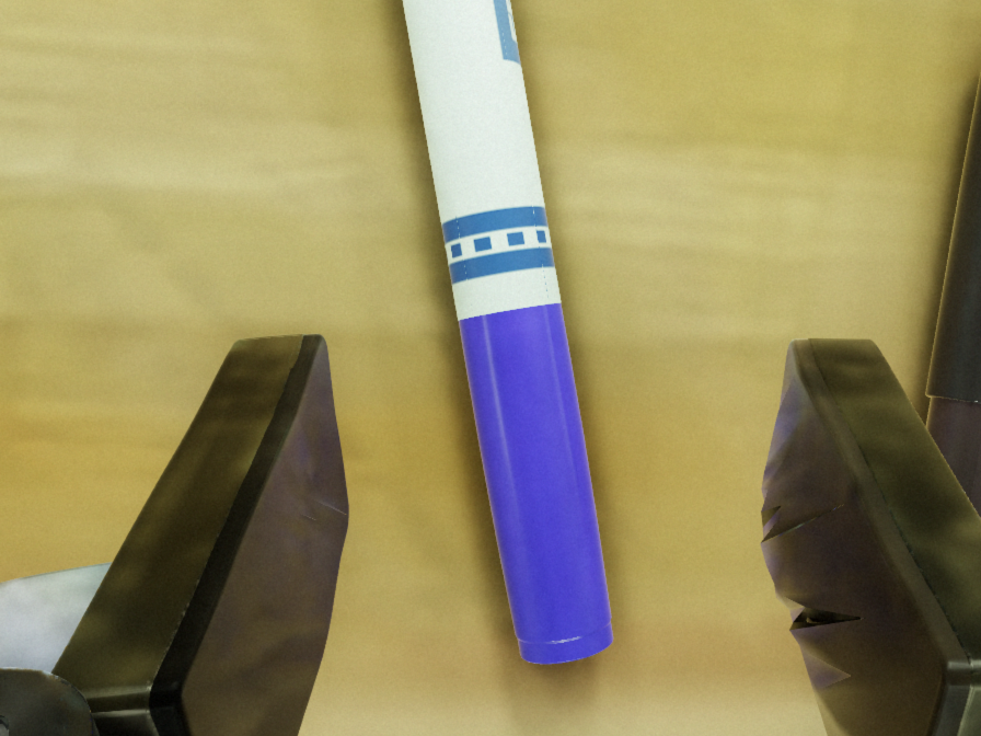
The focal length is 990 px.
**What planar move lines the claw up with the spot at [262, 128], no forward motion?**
Left: 39 millimeters, up: 8 millimeters.

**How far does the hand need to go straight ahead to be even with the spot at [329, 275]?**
48 millimeters.

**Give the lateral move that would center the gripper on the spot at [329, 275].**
Left: 30 millimeters.

